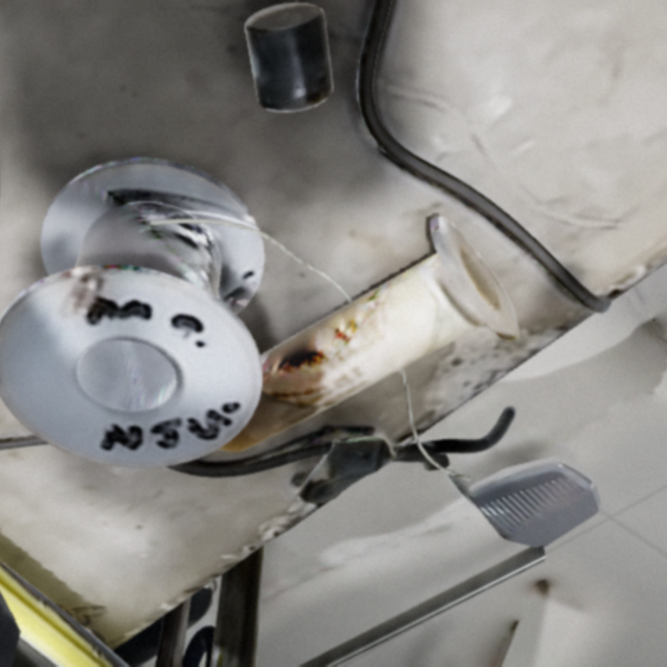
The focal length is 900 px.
> Are you pointing at the white solder spool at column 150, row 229 closely enough that the miss is under 0.9 inches? True or false?
False.
> how far do the fingers have to go forward to get to the black cable at column 367, row 104
Report lengths in inches. Digits only.
2.6
> Along the approach direction, how far must the gripper still advance to reach the flux syringe, in inches? Digits only.
1.9
> Estimate the left/right move needed to align the gripper with the black cable at column 367, row 104. Report lengths in inches. Digits only. Positive means left.
-0.4
> Distance of the white solder spool from the lens, in inches? Digits only.
7.3
> Compute the distance from the fingertips to the small black cap. Report lengths in inches. Digits only.
2.3
> From the tips of the fingers, how far is it to point column 532, row 238, in inches? Digits only.
3.5
